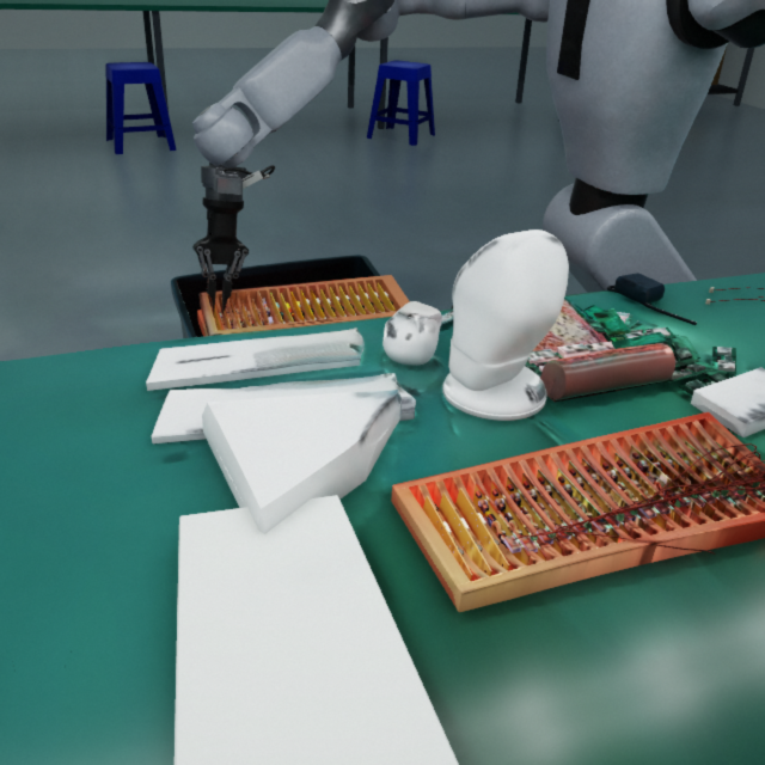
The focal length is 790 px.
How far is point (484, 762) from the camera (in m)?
0.533
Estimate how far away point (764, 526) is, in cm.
73.4
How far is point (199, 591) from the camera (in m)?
0.612
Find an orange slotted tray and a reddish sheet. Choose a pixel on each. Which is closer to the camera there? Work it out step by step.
Orange slotted tray: at (703, 435), depth ≈ 83.3 cm
Reddish sheet: at (557, 373), depth ≈ 92.7 cm
Comparison: 83.3 < 92.7
Closer: orange slotted tray
